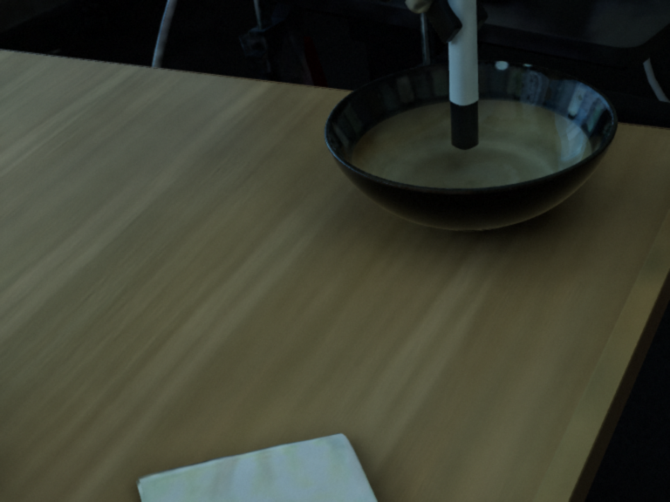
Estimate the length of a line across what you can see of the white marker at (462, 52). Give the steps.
Physical size ≈ 2.0 cm
Opposite edges: (448, 52), (477, 52)
Size in pixels = 477 - 448 = 29 px
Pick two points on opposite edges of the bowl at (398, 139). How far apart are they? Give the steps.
Physical size ≈ 19.2 cm
Opposite edges: (326, 145), (610, 145)
Size in pixels = 610 - 326 = 284 px
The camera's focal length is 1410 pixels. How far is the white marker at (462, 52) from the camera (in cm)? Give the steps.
Distance = focal length × physical size / size in pixels = 1410 × 2.0 / 29 = 97.2 cm
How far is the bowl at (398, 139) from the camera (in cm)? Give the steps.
Distance = focal length × physical size / size in pixels = 1410 × 19.2 / 284 = 95.3 cm
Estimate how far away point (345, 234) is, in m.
0.98
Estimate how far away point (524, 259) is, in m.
0.93
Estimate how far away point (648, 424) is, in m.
1.92
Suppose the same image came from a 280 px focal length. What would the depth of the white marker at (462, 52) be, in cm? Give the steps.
Distance = focal length × physical size / size in pixels = 280 × 2.0 / 29 = 19.3 cm
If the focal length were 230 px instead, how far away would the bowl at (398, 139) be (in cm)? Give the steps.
Distance = focal length × physical size / size in pixels = 230 × 19.2 / 284 = 15.5 cm
